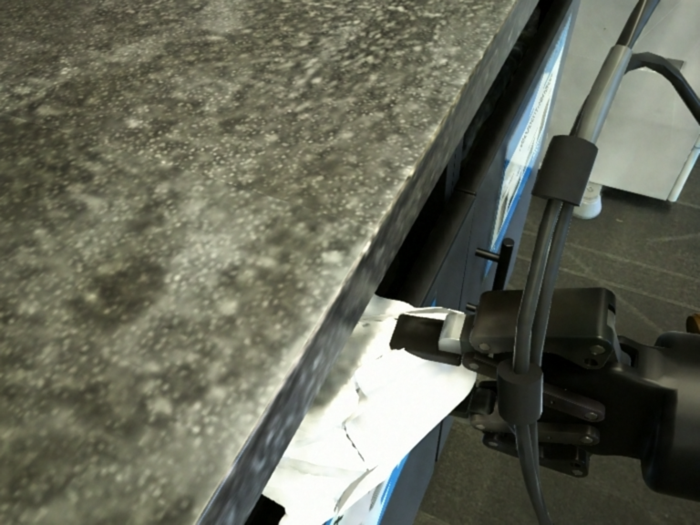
In terms of depth, which comes first from the camera: point (639, 251) or the bin cabinet door located at (454, 228)?
The bin cabinet door located at (454, 228)
How far is point (207, 445) from me, looking through this camera? Roughly is fine.
7 inches
Please compute the straight-line distance between the bin cabinet door located at (454, 228) and point (46, 75). Roughly is fine.
12 inches
How far does the camera sit from point (46, 75)? Roughly is fine.
12 inches
